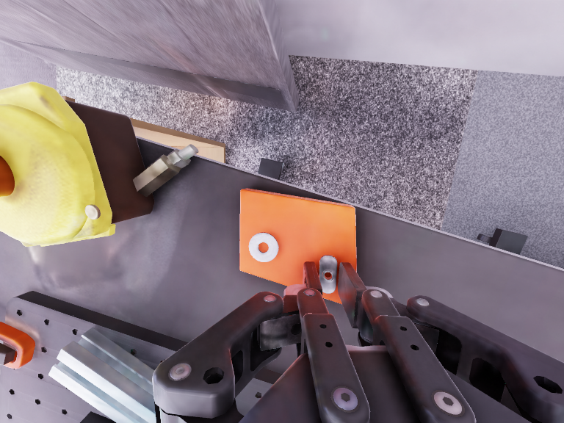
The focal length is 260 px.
- the emergency stop button @ (71, 177) depth value (centimeters): 12.3
- the slot nut @ (329, 287) or the clamp @ (6, 335) farther away: clamp
- the spot at (260, 186) distance to camera (centimeters): 18.5
- the emergency stop button @ (71, 177)–the clamp @ (6, 335) distance (centimeters): 18.0
- viewer distance to the metal washer @ (264, 255) (centimeters): 17.1
- the orange block @ (318, 229) distance from viewpoint (centimeters): 16.7
